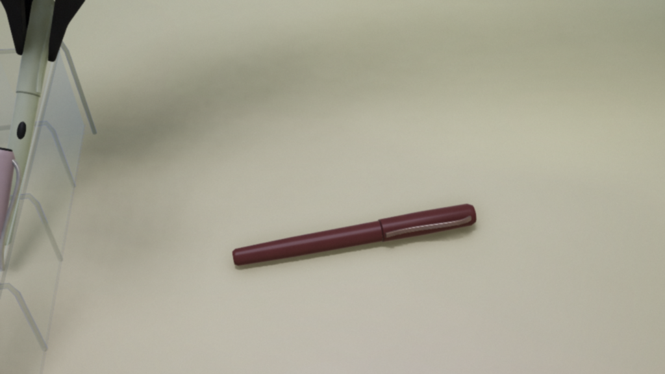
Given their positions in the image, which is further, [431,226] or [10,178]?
[431,226]

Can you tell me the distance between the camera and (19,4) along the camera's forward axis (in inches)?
16.04

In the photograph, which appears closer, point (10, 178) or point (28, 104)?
point (10, 178)

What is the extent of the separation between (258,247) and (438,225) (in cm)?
10.2

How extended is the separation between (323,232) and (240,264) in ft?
0.164

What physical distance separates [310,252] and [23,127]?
0.567 ft

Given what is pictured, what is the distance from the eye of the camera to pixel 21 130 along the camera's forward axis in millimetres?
434

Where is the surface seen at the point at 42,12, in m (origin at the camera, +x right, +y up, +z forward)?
(-0.162, 0.098, 0.439)

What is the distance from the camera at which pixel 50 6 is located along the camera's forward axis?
17.31 inches

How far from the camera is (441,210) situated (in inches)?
17.69

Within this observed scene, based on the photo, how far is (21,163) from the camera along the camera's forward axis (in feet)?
1.429

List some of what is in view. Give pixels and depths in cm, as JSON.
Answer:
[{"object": "dark red fountain pen", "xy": [445, 223], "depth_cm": 44.3}]

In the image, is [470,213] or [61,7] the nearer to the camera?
[61,7]

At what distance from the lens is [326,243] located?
17.38 inches

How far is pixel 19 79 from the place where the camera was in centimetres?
43.7

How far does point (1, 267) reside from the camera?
0.353 m

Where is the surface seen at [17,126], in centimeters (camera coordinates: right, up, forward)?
(-17.4, 3.4, 43.5)
